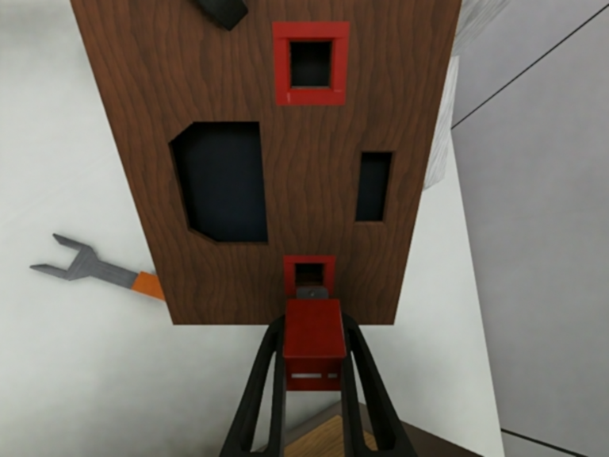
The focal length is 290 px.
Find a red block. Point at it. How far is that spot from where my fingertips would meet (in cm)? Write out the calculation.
Where the fingertips would meet: at (312, 323), depth ≈ 12.3 cm
Red block: at (319, 333), depth ≈ 10.7 cm
Forward = object depth − fingertip depth = 10.7 − 12.3 = -1.6 cm
Right of the fingertips ≈ 0.2 cm
Down from the fingertips ≈ -0.1 cm
Distance = √(forward² + right² + down²) = √((-1.6)² + 0.2² + (-0.1)²) = 1.6 cm
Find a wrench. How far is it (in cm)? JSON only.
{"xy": [89, 263], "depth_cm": 23.4}
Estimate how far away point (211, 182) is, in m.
0.141
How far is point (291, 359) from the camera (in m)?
0.100
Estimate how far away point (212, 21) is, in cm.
9.9
